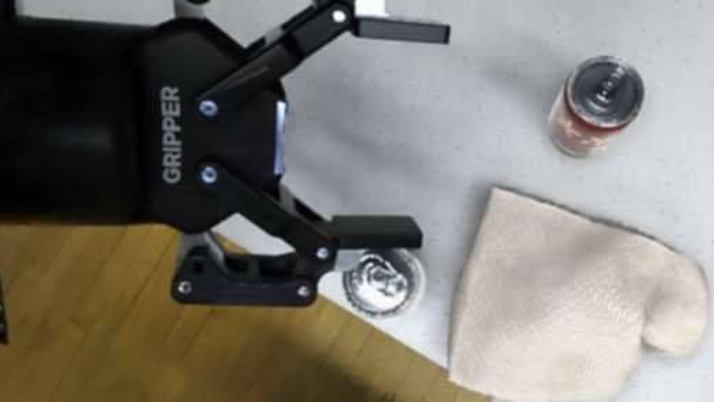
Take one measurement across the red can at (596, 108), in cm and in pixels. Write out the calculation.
Physical size ≈ 5.8 cm
Edge pixels: (567, 79), (620, 133)
Size in pixels = √((620 - 567)² + (133 - 79)²) = 76 px
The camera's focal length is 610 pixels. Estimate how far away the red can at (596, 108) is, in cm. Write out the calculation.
Depth = focal length · physical size / size in pixels = 610 · 5.8 / 76 = 46.6 cm
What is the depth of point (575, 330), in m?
0.459
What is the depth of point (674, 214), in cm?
52.3
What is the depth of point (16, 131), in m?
0.186
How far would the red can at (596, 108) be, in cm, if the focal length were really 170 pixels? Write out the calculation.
Depth = focal length · physical size / size in pixels = 170 · 5.8 / 76 = 13.0 cm
